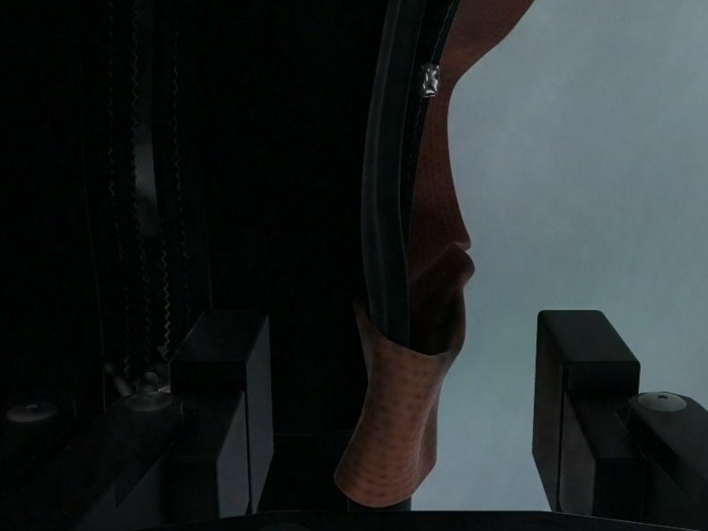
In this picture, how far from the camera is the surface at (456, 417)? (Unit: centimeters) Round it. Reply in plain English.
Relative to the camera, the surface at (456, 417) sits at a depth of 39 centimeters.
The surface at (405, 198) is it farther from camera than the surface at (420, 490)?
No.
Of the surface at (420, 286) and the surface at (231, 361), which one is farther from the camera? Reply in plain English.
Comparing the surface at (231, 361) with the surface at (420, 286), the object at greater depth is the surface at (420, 286).
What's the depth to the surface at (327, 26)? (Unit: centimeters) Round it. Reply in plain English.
The camera is separated from the surface at (327, 26) by 14 centimeters.
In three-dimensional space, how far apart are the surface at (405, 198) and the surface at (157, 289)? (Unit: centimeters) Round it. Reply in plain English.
Straight-line distance, the surface at (405, 198) to the surface at (157, 289): 18 centimeters.
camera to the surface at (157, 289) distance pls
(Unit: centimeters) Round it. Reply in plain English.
The picture puts the surface at (157, 289) at a depth of 32 centimeters.
